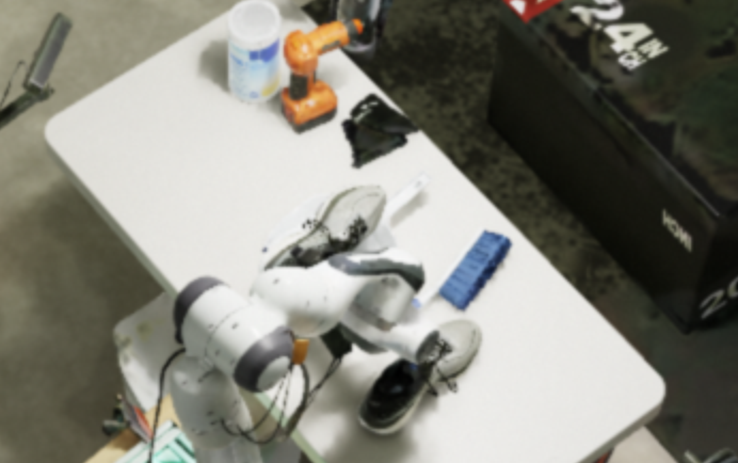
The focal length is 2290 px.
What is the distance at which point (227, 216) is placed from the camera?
445.5 cm

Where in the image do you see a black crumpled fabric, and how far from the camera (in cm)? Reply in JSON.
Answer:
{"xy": [370, 144], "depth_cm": 454.9}

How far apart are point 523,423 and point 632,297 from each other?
1.221 meters

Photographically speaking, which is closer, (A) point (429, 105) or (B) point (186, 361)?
(B) point (186, 361)

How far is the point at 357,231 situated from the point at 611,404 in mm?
568

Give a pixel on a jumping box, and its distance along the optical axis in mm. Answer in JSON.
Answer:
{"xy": [707, 161], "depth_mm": 5012}

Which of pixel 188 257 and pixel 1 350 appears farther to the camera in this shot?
pixel 1 350

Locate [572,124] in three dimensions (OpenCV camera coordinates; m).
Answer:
(0.466, -0.244, 5.275)

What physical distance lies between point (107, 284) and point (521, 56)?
1.103 m

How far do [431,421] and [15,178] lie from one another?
1.679 m

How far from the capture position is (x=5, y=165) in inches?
218.04

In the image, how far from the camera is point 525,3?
17.177 feet

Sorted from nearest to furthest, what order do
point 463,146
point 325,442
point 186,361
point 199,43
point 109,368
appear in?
point 186,361
point 325,442
point 199,43
point 109,368
point 463,146

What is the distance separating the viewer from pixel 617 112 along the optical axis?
5079 mm

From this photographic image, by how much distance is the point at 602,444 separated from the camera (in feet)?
13.866

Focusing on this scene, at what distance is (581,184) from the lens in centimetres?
539.5

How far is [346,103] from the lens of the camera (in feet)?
15.124

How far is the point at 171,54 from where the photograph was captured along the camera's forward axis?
465.8 cm

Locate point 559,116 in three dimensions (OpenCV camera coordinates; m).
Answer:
(0.440, -0.266, 5.307)
